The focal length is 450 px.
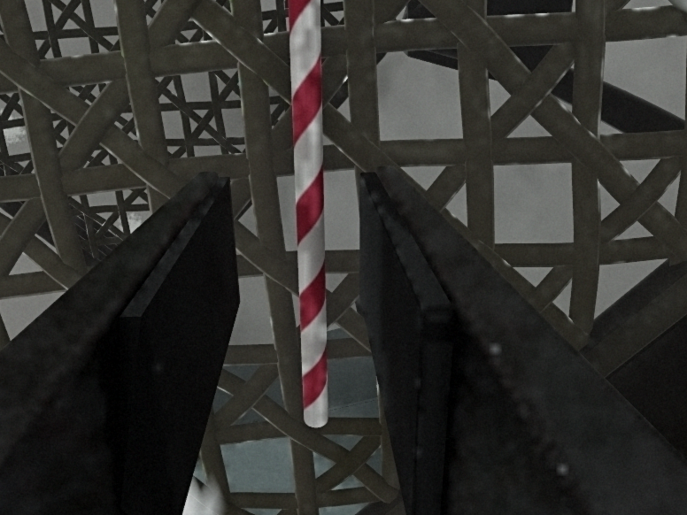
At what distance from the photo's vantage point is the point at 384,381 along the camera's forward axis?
2.72 inches

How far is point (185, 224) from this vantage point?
0.210 feet

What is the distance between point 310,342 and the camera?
0.383 ft

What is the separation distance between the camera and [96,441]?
0.04 m

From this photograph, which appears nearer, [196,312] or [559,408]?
[559,408]

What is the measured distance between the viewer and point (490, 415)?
0.04 metres

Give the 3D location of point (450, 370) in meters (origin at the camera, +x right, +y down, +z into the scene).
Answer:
(0.010, 0.010, 0.046)

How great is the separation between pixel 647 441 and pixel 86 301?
0.144ft

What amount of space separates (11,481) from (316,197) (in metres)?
0.08

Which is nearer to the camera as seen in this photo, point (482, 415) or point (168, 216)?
point (482, 415)

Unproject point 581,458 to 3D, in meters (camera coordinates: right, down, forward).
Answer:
(0.013, 0.011, 0.028)

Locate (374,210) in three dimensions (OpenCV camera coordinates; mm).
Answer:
(5, -8, 70)

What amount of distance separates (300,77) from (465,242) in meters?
0.06

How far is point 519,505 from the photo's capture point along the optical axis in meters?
0.03

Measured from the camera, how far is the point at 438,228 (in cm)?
5.9

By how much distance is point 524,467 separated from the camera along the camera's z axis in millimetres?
31

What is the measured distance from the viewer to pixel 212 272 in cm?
7.2

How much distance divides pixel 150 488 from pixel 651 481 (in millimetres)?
42

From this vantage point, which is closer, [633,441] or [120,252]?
[633,441]

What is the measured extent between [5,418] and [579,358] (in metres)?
0.04
